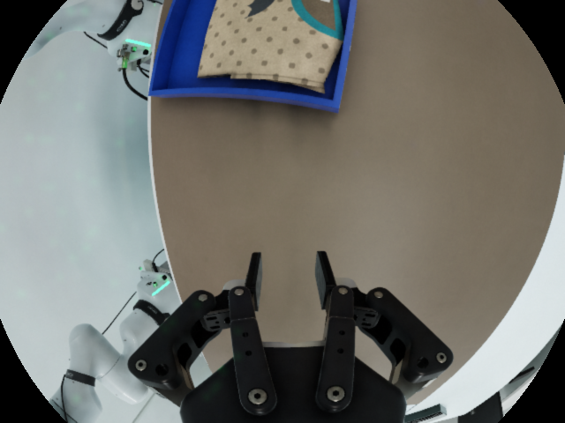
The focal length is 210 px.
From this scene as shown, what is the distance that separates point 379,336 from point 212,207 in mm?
298

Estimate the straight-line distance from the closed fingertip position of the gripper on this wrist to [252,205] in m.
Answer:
0.173

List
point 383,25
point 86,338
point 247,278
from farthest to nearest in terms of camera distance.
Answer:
point 86,338 → point 383,25 → point 247,278

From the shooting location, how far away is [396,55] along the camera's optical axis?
186mm

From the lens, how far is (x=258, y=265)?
0.412 ft

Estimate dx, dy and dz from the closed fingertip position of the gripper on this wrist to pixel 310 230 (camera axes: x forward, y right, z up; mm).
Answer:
(149, 35, 9)

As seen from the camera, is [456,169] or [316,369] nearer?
[316,369]

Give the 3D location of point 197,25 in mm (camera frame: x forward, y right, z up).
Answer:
(222, -138, 302)

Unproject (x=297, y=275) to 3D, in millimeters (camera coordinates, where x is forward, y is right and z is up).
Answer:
(328, 24, -104)

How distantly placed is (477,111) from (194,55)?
428mm

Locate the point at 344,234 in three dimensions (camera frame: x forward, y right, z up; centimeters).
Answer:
(28.5, 8.8, -3.3)

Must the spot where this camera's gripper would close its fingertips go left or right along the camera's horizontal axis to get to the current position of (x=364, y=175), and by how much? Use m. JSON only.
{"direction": "right", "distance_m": 0.101}

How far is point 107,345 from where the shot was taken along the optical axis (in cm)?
30.1

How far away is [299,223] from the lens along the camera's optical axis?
297 mm

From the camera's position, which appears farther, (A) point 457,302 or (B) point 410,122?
(A) point 457,302

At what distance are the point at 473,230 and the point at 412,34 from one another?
30.0 cm

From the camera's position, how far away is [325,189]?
27.2 cm

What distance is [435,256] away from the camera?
25.8 cm

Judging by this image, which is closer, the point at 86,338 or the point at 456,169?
the point at 456,169

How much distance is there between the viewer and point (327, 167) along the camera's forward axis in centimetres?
26.2

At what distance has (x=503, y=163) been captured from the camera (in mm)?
181

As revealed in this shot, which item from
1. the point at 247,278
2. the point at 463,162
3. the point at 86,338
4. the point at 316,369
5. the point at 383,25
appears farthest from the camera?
the point at 86,338

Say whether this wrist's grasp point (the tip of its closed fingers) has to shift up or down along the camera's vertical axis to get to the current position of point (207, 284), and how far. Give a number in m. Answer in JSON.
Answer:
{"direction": "down", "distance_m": 0.113}

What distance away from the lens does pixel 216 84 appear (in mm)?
252

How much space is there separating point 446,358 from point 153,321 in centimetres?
62.2

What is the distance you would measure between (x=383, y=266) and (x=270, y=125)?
264 mm

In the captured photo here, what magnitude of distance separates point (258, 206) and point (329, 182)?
0.109 meters
